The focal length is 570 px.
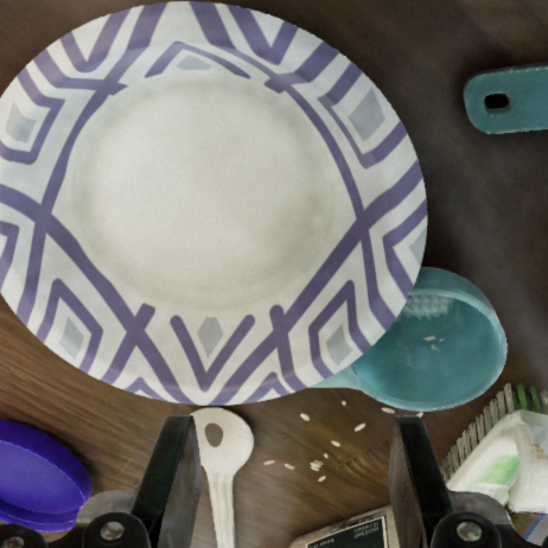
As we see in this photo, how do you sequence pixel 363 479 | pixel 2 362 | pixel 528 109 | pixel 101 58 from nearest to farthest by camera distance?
pixel 101 58 → pixel 528 109 → pixel 2 362 → pixel 363 479

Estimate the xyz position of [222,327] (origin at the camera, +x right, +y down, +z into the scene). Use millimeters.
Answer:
(-21, 22, 229)

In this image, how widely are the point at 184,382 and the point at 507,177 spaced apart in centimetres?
14.7

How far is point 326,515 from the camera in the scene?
325mm

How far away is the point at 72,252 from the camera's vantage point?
0.211m

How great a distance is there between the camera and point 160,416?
0.278 m

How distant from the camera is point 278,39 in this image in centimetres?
14.4

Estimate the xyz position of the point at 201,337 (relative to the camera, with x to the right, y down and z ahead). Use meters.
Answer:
(-0.030, 0.025, 0.228)

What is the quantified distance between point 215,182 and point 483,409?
0.173m

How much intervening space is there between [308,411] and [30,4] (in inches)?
8.51

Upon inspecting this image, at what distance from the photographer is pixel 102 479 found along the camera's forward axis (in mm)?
312

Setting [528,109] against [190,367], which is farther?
[190,367]

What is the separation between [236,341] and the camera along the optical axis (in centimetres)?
22.6

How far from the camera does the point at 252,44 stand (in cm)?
14.5

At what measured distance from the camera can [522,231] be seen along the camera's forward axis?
0.695ft

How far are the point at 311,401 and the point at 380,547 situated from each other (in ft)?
0.335

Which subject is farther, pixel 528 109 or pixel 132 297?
pixel 132 297
